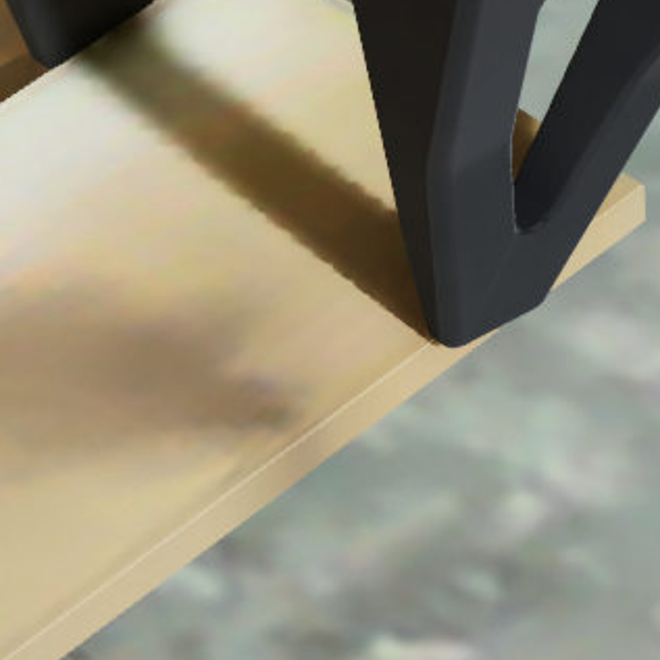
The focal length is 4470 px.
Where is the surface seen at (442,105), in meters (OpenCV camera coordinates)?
(0.011, -0.021, 0.424)

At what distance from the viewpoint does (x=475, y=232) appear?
45.0cm

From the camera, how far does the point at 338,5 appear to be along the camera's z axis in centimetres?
50.4

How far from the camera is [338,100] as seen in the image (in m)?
0.494

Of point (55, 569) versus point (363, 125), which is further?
point (363, 125)

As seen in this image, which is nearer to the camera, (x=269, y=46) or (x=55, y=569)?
(x=55, y=569)

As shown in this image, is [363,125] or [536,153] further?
[363,125]

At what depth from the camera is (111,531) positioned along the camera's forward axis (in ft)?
1.485

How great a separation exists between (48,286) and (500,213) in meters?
0.054

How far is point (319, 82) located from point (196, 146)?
0.016 meters

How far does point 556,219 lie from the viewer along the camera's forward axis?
462mm

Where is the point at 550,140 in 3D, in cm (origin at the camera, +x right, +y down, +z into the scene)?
(2.3, -1.9, 46.0)

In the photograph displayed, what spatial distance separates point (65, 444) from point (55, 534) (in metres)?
0.012

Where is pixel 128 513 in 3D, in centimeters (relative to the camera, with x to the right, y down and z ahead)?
(-2.0, 1.9, 45.4)

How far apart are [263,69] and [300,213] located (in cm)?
2.3

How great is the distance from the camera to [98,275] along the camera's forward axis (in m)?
0.478

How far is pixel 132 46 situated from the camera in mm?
502

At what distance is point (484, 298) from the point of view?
1.515 feet

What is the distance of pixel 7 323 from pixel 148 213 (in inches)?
0.84

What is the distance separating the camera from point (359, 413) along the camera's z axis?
46.4cm
